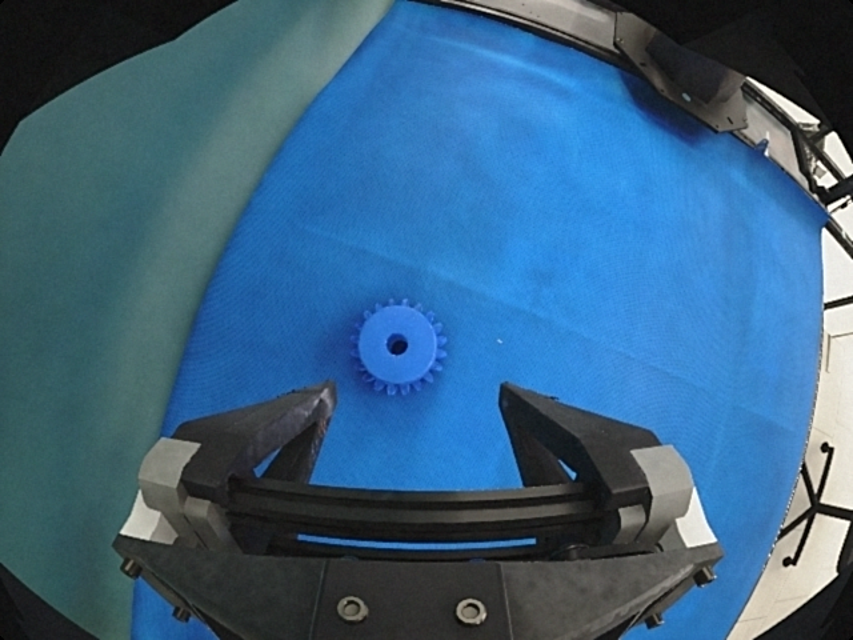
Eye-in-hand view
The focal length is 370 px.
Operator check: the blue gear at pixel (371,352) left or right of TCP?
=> Left
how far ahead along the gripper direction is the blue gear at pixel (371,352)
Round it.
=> 6 cm
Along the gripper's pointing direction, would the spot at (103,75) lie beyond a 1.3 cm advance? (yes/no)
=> Yes
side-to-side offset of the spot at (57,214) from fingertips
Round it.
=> Left: 21 cm
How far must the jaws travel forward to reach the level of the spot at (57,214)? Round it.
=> 1 cm
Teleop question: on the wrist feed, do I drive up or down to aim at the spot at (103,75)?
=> Up
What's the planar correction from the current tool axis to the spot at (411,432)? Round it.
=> Left: 1 cm; down: 9 cm
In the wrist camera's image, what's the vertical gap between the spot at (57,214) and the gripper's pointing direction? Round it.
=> Up: 10 cm
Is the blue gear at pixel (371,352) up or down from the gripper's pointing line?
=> Down
